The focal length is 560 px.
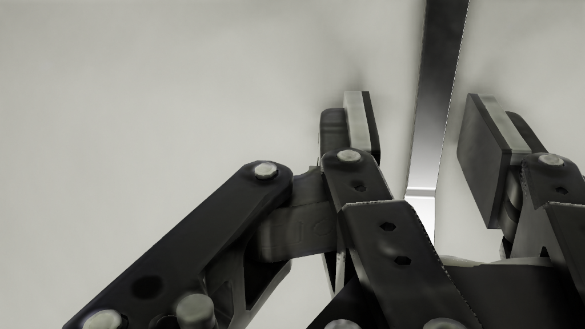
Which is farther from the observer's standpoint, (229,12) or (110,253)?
(110,253)

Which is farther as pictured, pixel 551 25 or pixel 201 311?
pixel 551 25

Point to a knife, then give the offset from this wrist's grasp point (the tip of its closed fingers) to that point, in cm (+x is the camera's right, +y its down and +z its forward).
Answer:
(431,59), offset (0.3, -1.7, -1.1)

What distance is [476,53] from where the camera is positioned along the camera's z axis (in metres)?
0.158

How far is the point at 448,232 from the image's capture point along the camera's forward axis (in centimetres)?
18.8

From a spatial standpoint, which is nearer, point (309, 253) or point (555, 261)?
point (555, 261)

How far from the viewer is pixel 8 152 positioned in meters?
0.181

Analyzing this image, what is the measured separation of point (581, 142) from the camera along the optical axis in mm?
169

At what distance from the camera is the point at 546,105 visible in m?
0.164

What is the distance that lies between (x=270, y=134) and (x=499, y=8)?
0.074m

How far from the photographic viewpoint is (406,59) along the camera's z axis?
0.524ft

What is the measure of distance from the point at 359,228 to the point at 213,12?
0.089 m

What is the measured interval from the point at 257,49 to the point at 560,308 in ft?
0.346

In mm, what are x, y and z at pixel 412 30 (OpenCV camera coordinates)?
(33, -37, 156)

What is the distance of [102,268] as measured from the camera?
20.2 cm

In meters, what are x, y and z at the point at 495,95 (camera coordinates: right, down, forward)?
(0.059, -0.020, 0.164)

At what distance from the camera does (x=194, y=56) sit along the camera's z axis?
162 mm

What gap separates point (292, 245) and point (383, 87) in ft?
0.211
